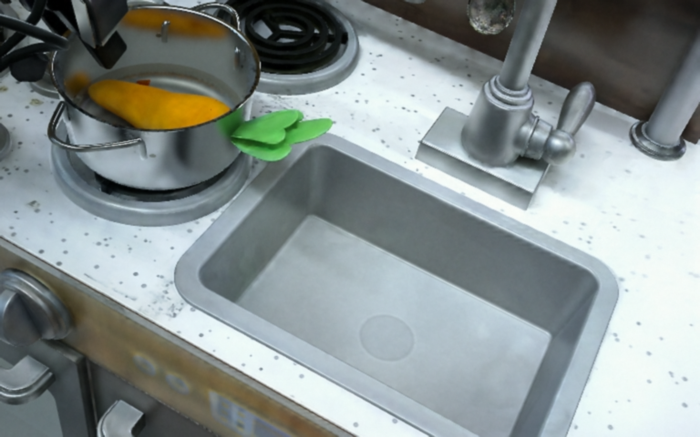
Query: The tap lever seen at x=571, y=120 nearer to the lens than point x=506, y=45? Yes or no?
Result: yes
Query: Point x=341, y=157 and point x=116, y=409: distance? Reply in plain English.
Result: Measured in 3D, the distance from point x=341, y=157 to point x=116, y=409 is 24.0 cm.
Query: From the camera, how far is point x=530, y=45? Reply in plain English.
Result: Point x=530, y=45 is at a depth of 53.4 cm.
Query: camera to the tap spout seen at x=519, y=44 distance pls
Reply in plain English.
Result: The depth of the tap spout seen at x=519, y=44 is 53.6 cm.
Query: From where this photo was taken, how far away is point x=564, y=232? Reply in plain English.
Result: The camera's distance to point x=564, y=232 comes out to 58.5 cm.
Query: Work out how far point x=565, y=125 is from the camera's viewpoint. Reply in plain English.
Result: From the viewpoint of this photo, point x=565, y=125 is 58.5 cm away.
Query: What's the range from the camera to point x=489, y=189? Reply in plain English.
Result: Seen from the camera, point x=489, y=189 lies at a depth of 59.7 cm.
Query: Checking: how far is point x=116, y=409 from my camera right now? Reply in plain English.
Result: Point x=116, y=409 lies at roughly 58.3 cm from the camera.
